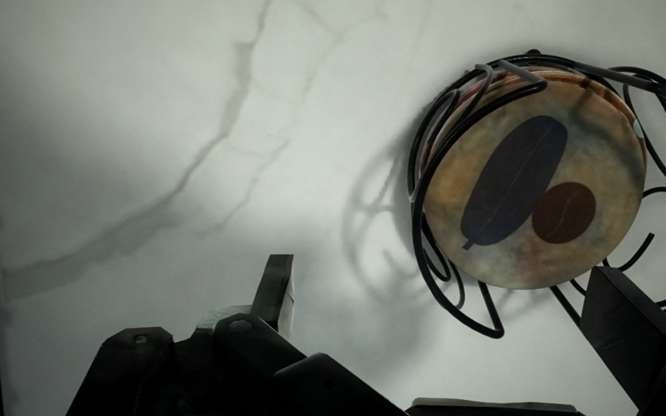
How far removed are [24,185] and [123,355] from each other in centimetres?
23.2

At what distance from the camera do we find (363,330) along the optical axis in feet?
1.053

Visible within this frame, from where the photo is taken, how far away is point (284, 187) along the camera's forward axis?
0.292m

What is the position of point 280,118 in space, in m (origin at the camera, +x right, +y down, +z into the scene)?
(-0.027, -0.046, 0.280)

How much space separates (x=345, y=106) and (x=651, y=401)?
209mm

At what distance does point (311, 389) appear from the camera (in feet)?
0.299

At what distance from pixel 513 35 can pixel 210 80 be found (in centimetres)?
15.0

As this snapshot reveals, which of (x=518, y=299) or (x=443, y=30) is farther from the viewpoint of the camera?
(x=518, y=299)

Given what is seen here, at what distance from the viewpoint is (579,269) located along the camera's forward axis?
0.858ft

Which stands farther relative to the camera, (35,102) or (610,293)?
(35,102)

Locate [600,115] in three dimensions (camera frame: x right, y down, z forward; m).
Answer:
(0.116, -0.040, 0.236)

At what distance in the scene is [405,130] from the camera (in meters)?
0.280

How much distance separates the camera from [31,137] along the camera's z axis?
286 millimetres

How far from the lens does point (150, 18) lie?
0.868 ft

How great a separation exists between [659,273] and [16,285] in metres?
0.365

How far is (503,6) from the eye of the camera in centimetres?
25.9

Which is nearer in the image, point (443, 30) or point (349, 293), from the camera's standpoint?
point (443, 30)

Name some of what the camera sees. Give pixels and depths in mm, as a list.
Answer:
- wire coaster holder (640, 82): 198 mm
